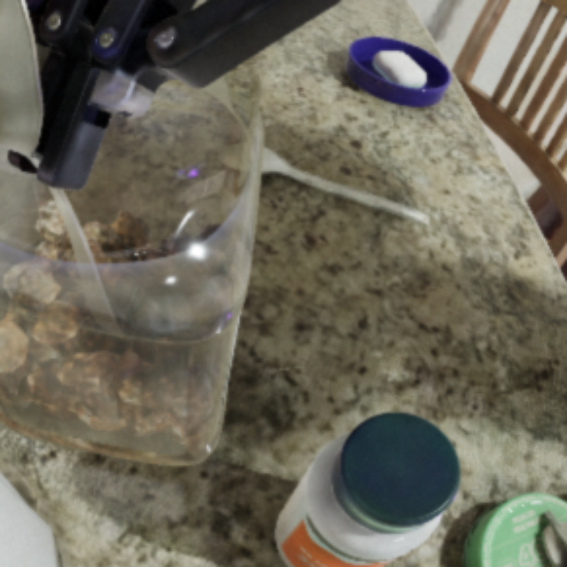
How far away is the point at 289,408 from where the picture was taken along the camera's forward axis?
0.286 metres

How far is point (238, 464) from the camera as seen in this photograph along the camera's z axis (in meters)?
0.261

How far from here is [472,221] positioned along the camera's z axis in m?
0.410

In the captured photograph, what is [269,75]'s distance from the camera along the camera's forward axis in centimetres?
50.1

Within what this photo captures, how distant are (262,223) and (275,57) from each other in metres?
0.248

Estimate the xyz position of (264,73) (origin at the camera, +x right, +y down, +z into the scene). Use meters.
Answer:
(-0.021, -0.206, 0.501)

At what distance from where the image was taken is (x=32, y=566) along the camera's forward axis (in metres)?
0.174

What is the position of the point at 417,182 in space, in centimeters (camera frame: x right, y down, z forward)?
(11.1, -8.2, 43.0)

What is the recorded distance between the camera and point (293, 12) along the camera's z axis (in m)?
0.137

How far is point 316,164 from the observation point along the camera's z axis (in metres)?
0.422

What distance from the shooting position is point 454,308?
349 mm

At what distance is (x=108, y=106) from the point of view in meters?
0.141

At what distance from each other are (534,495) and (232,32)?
26.1cm

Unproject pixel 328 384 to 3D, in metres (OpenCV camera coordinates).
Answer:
(0.024, 0.057, 0.299)

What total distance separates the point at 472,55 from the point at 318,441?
102.5 cm
